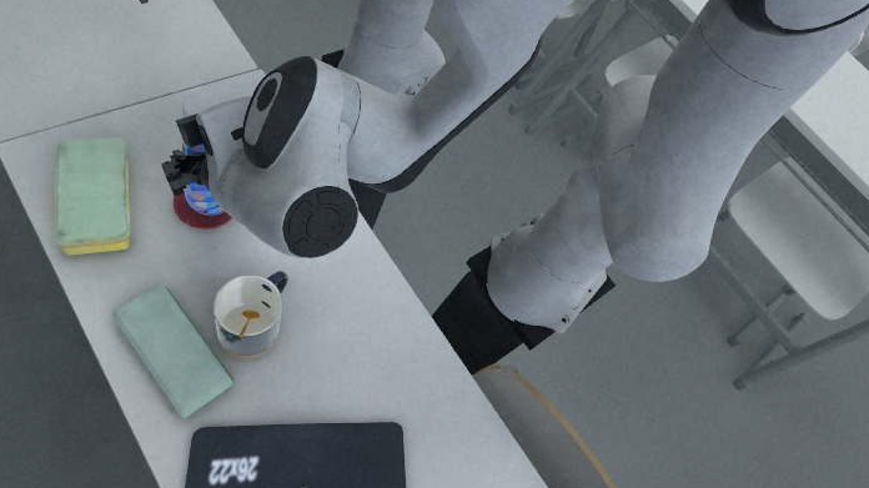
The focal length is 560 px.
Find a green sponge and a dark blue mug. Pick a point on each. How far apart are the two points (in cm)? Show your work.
Green sponge: at (194, 380), depth ≈ 67.3 cm
Dark blue mug: at (246, 288), depth ≈ 71.7 cm
Gap across the image ≈ 11.5 cm
Depth gap = 71.7 - 67.3 = 4.4 cm
Distance = √(gap across the image² + depth gap²) = √(11.5² + 4.4²) = 12.3 cm
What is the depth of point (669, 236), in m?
0.54
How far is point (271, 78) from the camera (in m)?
0.50
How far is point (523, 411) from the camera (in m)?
0.82
